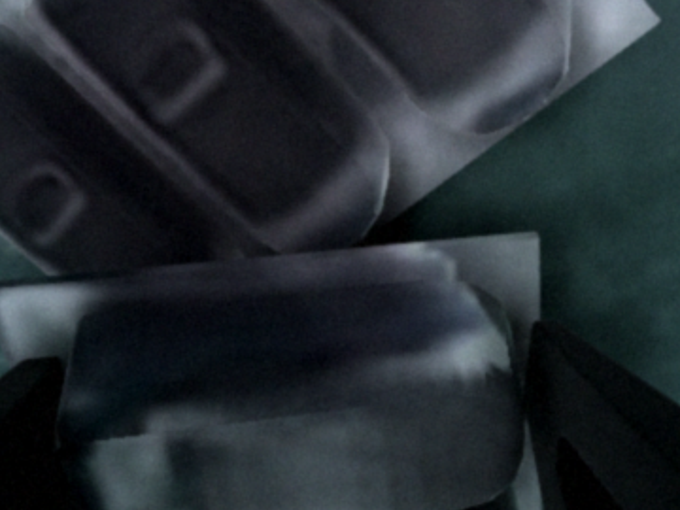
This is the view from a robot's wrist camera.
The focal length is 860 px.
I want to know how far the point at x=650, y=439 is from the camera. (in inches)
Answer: 3.1 in.
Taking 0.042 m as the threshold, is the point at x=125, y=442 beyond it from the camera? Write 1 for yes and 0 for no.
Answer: 1
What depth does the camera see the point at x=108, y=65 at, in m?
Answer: 0.104 m.
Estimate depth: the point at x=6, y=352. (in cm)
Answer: 10.0 cm.
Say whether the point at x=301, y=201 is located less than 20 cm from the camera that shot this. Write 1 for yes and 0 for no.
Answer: 1
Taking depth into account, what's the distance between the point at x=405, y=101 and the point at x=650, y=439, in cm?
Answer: 5.1 cm.
